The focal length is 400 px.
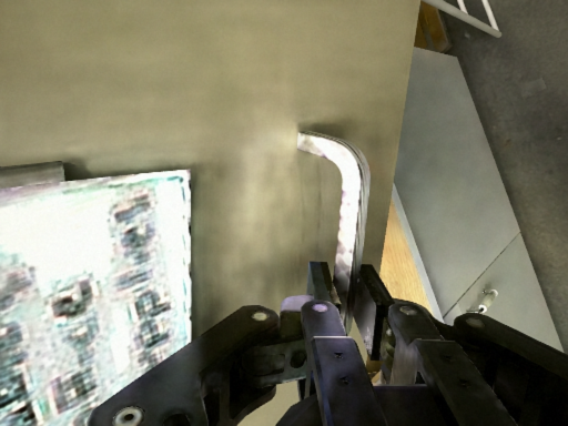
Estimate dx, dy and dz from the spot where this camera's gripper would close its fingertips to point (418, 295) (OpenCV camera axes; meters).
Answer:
(0.221, 0.118, 0.559)

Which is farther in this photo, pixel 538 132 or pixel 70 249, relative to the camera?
pixel 538 132

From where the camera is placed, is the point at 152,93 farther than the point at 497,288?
No

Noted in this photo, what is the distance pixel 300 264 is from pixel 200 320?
57mm

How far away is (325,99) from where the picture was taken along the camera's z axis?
0.17 meters

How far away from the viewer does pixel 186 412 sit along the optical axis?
8.2cm

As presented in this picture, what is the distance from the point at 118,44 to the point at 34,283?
6.0cm

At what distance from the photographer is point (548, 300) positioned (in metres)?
1.39

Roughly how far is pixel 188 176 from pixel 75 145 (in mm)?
29

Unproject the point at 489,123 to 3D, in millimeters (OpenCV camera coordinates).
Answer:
(711, -309, 1397)

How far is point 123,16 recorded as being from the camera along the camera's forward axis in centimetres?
9.7

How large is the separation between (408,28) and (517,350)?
0.539ft

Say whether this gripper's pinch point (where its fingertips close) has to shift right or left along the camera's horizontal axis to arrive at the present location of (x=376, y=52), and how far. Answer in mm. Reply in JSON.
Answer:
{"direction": "right", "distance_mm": 20}

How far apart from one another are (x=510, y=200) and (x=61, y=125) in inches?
61.26

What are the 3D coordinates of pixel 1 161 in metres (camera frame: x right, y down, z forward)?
(-0.060, -0.011, 0.085)

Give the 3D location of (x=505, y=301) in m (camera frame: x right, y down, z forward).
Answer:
(0.574, 0.229, 1.049)

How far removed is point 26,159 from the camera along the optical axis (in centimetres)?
8.9

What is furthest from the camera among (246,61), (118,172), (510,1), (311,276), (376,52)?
(510,1)

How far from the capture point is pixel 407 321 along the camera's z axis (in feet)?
0.40

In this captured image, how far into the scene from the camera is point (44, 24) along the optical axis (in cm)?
8.5

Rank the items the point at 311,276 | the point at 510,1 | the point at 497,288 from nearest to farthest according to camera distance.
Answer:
the point at 311,276
the point at 497,288
the point at 510,1

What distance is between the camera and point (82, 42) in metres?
0.09

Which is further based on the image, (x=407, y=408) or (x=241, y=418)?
(x=241, y=418)

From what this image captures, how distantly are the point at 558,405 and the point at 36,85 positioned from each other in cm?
15.1

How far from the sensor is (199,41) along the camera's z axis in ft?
0.38

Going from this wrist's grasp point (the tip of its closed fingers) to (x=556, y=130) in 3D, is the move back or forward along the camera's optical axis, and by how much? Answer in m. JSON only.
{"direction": "forward", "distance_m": 1.106}

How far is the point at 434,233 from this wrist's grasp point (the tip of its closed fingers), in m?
0.75
